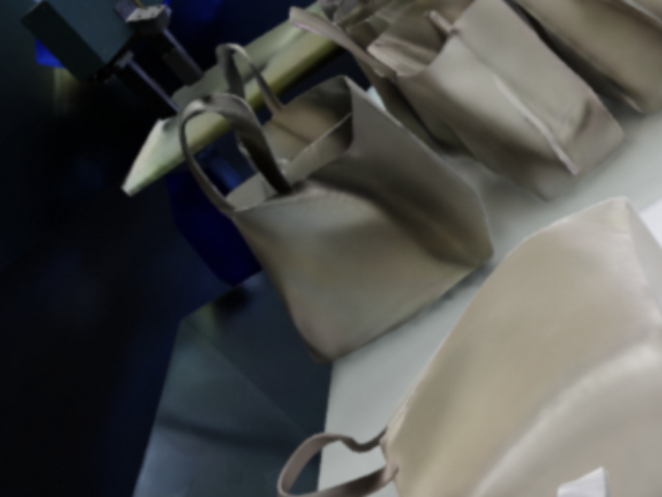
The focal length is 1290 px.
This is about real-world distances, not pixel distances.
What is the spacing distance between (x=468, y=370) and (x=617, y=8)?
24.18 inches

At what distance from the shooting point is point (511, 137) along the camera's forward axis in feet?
4.78

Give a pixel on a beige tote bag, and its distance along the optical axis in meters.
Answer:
[341, 274], 1.502 meters

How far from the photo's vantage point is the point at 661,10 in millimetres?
1369

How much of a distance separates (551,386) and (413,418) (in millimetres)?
180

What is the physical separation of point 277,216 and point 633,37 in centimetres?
45.8

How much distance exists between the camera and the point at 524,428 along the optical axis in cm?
91.9

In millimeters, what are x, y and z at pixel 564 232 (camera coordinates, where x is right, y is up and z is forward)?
(188, 13, 1034)

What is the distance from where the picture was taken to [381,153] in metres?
1.39

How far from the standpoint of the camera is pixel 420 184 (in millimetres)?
1413

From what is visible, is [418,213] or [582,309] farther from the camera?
[418,213]

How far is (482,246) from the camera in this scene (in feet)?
4.74

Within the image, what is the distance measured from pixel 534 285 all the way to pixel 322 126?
56.5 centimetres

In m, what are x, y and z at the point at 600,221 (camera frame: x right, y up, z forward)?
(0.220, 0.022, 1.046)

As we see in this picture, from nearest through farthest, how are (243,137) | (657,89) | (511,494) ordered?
(511,494) → (243,137) → (657,89)

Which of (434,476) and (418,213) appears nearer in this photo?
(434,476)

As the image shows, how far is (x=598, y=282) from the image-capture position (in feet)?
3.16

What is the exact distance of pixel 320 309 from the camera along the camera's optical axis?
5.084 ft
